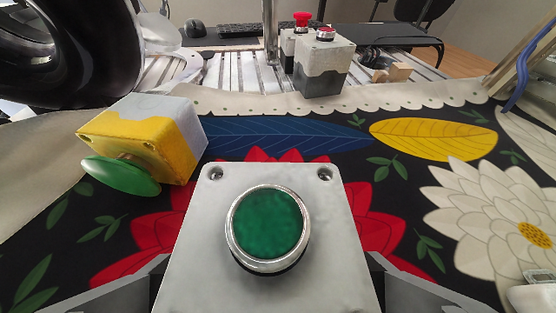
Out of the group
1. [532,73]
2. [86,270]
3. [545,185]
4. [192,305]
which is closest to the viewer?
[192,305]

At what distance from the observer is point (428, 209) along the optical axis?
0.570 ft

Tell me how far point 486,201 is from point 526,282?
0.073m

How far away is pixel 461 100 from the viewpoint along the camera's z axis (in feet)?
0.988

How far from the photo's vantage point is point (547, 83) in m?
0.258

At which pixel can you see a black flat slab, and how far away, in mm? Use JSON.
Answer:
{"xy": [363, 33], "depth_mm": 505}

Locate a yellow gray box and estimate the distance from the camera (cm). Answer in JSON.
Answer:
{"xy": [140, 131], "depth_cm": 13.8}

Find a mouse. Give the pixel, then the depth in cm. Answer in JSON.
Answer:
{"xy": [194, 29], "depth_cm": 48.7}

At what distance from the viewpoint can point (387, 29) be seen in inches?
21.01

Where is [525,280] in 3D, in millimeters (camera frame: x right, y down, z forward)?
(200, 100, 136)

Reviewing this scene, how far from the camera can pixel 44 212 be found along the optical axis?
0.165 meters

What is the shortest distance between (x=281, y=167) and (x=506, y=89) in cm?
45.9

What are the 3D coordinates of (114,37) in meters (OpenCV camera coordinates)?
(-0.179, -0.129, 0.184)

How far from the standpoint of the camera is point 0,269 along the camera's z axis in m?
0.135

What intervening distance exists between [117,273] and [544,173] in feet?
1.525

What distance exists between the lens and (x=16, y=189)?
17.1 cm

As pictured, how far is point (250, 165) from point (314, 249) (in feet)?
0.154

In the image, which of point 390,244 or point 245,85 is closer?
point 390,244

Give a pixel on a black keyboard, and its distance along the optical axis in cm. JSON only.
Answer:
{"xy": [232, 32], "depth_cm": 49.2}

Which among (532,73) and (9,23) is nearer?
(9,23)

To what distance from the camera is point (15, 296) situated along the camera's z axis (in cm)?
12.5
